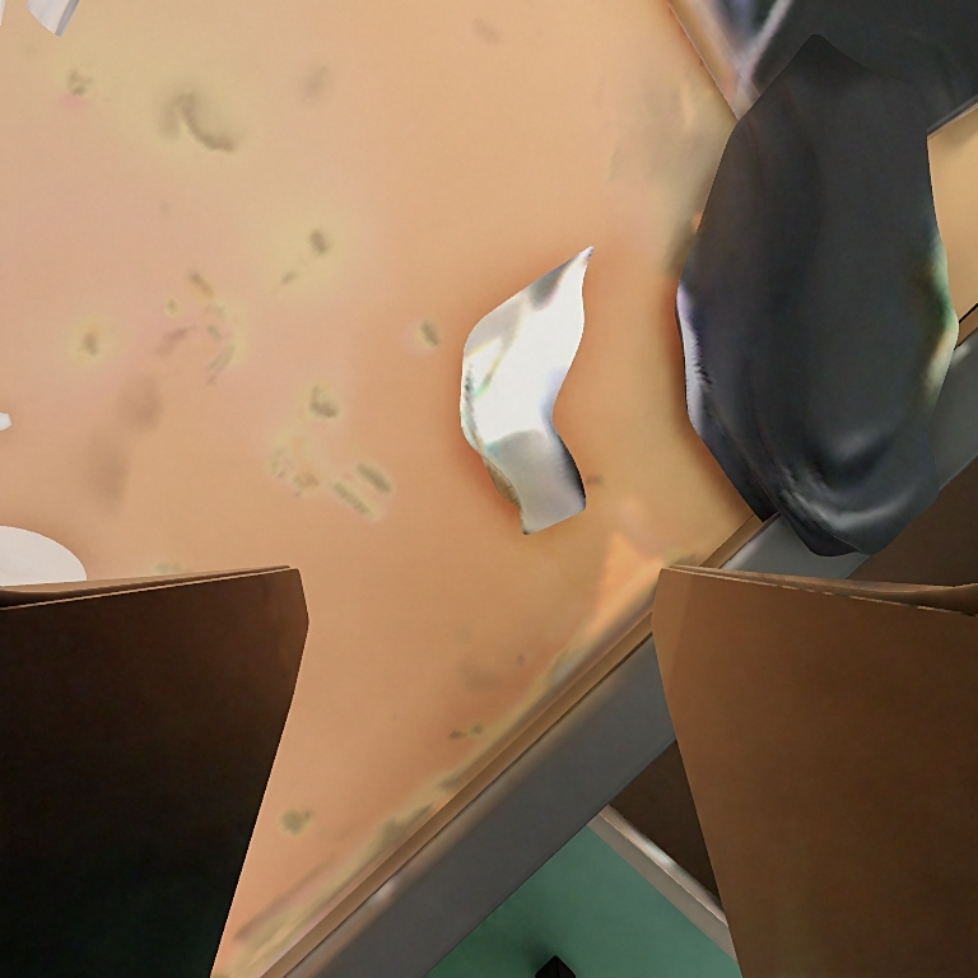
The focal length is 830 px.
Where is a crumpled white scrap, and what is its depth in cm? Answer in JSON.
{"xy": [527, 371], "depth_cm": 19.9}
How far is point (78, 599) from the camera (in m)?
0.058
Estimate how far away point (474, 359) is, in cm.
20.1
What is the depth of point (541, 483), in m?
0.201
